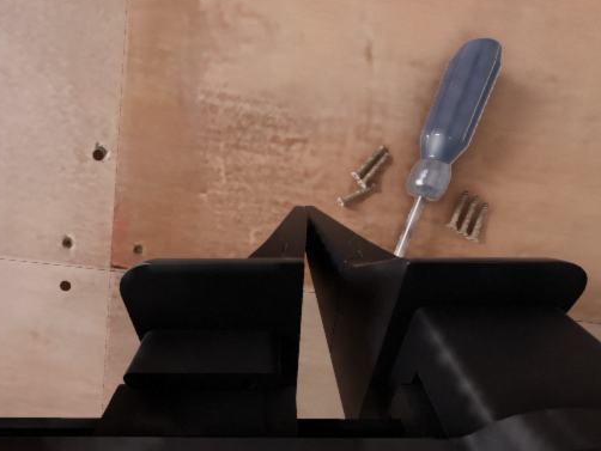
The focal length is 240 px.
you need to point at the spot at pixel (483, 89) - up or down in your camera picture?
up
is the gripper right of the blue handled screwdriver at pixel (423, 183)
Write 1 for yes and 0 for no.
0
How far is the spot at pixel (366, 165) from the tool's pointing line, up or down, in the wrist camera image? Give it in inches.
up: 0.2
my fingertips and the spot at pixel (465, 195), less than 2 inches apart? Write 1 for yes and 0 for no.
0
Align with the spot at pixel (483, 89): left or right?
right
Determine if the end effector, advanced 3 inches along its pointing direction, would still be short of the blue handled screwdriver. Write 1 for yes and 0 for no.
0
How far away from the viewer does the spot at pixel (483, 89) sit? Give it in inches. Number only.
5.5
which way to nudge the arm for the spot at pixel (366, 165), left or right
right
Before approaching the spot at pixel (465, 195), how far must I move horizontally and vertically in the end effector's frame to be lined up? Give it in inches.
right: 4.6; down: 0.6
